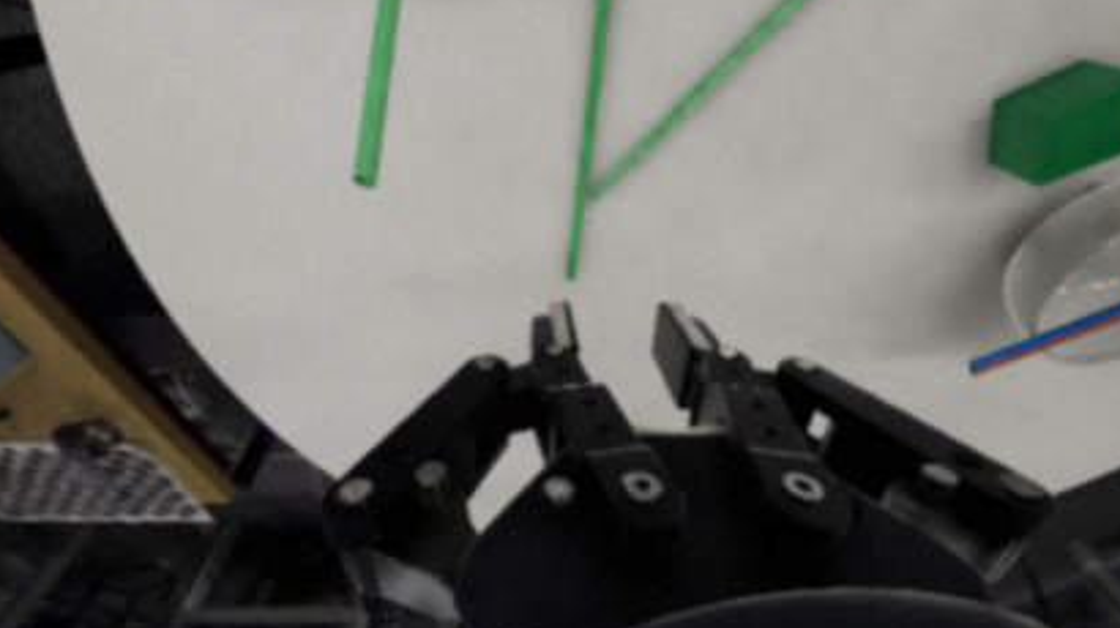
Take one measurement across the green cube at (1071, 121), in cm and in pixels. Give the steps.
Physical size ≈ 6.6 cm
Edges: (1052, 74), (1089, 165)
Size in pixels = √((1089 - 1052)² + (165 - 74)²) = 98 px
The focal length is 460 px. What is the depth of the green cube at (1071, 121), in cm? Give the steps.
Distance from the camera = focal length · physical size / size in pixels = 460 · 6.6 / 98 = 31.0 cm
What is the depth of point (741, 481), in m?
0.09
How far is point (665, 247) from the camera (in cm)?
39.8
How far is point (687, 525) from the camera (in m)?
0.08
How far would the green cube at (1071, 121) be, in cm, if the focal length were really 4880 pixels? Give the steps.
Distance from the camera = focal length · physical size / size in pixels = 4880 · 6.6 / 98 = 328.7 cm
